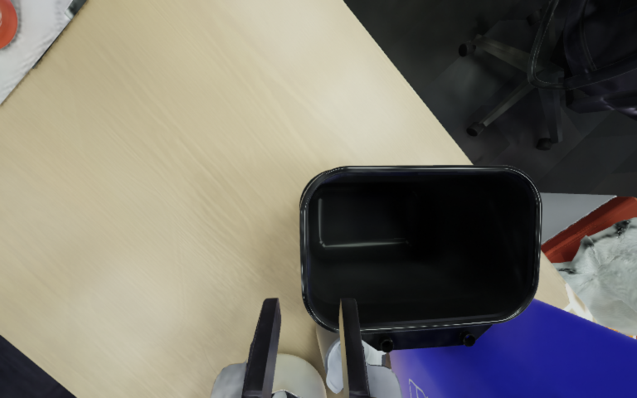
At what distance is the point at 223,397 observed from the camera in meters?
0.079

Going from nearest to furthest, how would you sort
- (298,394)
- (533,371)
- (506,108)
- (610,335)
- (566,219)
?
(533,371), (610,335), (298,394), (566,219), (506,108)

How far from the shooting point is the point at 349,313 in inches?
3.99

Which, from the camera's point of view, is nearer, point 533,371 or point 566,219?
point 533,371

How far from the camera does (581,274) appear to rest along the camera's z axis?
55.8 centimetres

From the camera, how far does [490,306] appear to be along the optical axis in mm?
200

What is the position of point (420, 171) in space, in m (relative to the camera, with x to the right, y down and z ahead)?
(0.076, -0.021, 0.172)

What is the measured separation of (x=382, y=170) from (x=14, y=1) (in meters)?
0.553

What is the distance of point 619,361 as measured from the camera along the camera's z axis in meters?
0.163

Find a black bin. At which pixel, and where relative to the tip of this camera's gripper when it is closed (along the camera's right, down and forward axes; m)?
[424, 243], offset (0.155, 0.009, 0.216)

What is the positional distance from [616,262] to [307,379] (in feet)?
2.410

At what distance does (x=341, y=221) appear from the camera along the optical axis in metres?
0.333

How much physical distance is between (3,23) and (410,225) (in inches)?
24.32

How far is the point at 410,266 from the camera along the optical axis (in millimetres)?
293

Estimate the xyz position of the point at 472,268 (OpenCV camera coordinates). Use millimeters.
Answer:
(163, 73, 245)

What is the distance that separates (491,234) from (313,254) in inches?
7.88

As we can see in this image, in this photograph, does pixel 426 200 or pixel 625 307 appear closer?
pixel 426 200

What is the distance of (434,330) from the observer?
0.182 metres
